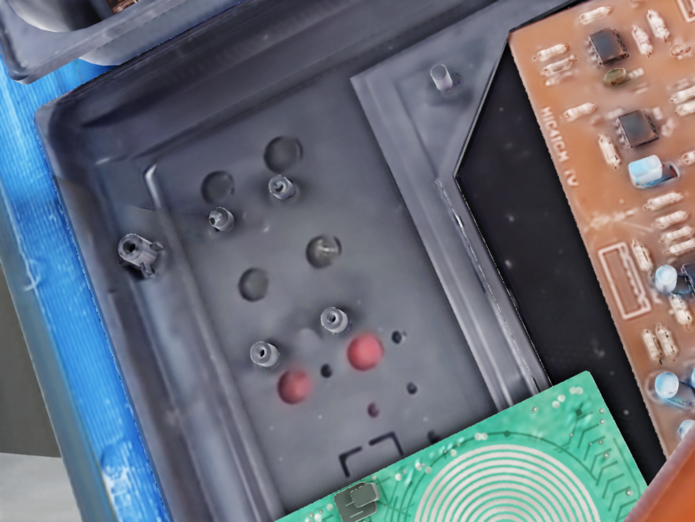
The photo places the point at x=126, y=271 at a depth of thirty-three centimetres.
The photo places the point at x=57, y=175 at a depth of thirty-three centimetres.
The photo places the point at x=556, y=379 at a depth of thirty centimetres.
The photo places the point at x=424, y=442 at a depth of thirty-one centimetres.
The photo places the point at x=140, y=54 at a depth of thirty-four centimetres.
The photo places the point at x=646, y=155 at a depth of thirty centimetres.
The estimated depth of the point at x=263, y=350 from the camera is thirty-two centimetres.
